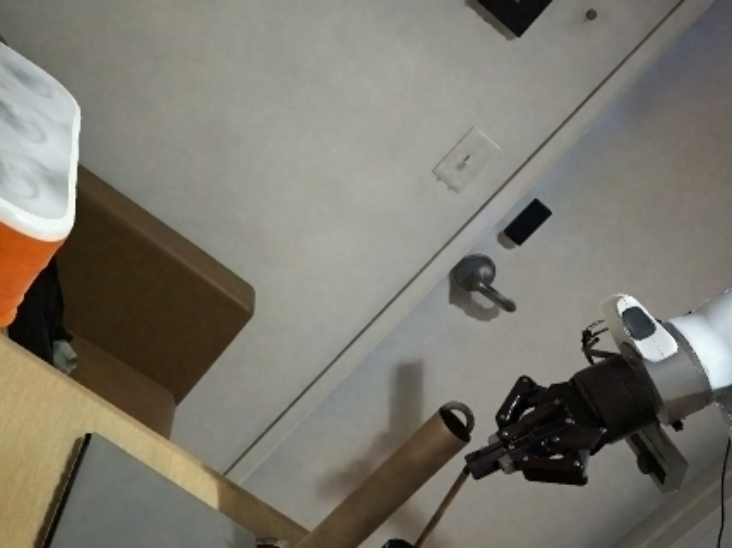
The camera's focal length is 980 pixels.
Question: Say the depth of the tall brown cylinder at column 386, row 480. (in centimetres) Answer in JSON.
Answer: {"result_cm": 107}

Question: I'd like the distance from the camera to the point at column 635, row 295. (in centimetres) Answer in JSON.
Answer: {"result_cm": 212}

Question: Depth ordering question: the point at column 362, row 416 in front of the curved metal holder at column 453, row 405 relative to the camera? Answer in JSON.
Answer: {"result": false}

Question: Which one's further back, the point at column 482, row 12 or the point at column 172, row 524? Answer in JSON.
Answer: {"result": "point at column 482, row 12"}

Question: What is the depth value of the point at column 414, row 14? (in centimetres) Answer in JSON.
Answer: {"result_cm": 174}

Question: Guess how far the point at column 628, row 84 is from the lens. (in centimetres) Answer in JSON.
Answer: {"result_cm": 181}

